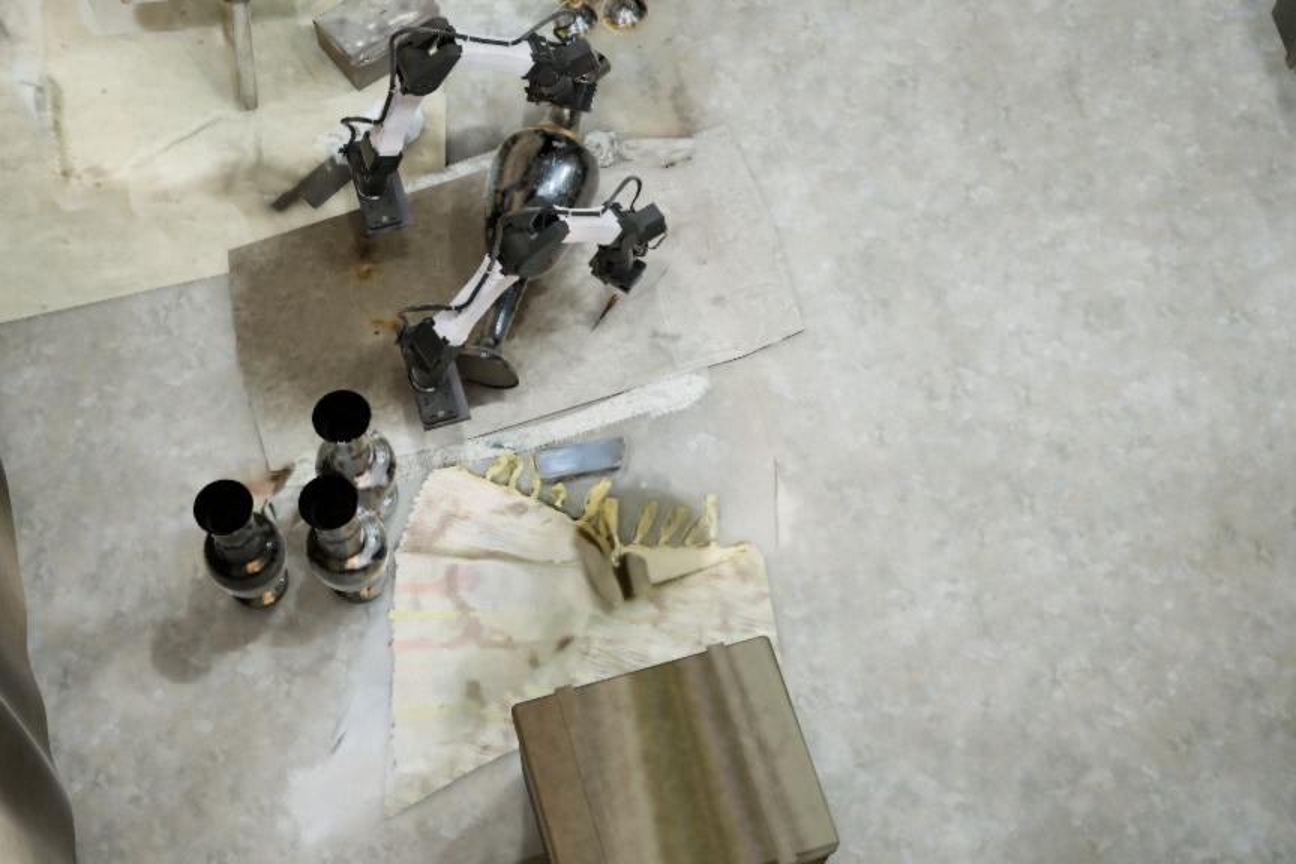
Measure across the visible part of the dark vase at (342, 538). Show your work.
True size ≈ 15.1 cm
Endpoints: (309, 564), (374, 516)
Size in the image = √((374 - 309)² + (564 - 516)²) = 81 px
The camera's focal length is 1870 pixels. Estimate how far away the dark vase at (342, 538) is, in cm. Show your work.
Distance from the camera = focal length · true size / size in the image = 1870 · 15.1 / 81 = 348.6 cm
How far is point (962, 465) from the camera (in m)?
3.708
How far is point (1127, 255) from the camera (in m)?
3.891
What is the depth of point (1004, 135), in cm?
402.0
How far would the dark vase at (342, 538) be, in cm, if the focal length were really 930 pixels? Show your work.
Distance from the camera = focal length · true size / size in the image = 930 · 15.1 / 81 = 173.4 cm
